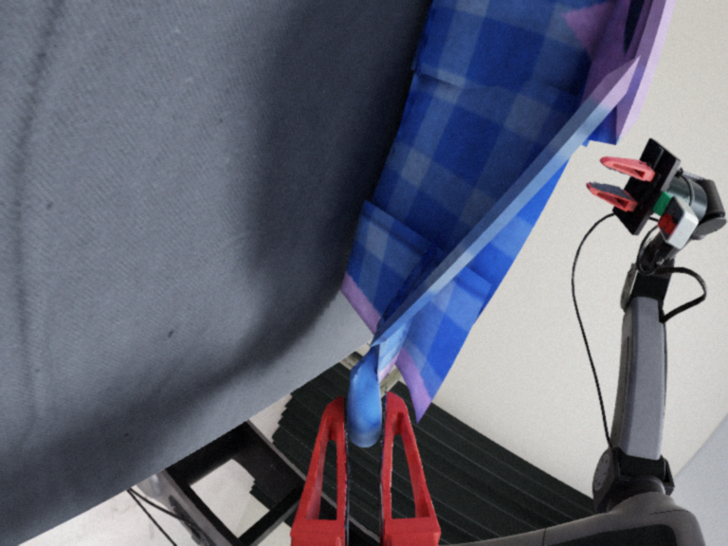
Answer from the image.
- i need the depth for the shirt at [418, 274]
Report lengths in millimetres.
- 123 mm.
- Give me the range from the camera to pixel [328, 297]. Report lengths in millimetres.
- 201 mm.
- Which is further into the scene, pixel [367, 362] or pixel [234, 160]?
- Pixel [367, 362].
